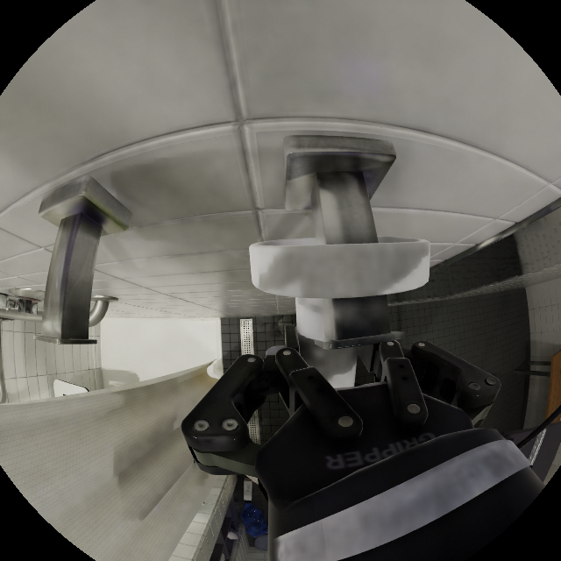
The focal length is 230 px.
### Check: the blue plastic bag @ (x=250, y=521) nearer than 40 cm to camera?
no

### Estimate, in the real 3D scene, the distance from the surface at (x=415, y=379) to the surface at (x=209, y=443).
about 8.1 cm

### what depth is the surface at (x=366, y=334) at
about 7.9 cm

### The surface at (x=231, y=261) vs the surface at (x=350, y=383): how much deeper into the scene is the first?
about 10.9 cm

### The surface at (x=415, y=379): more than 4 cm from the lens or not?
yes

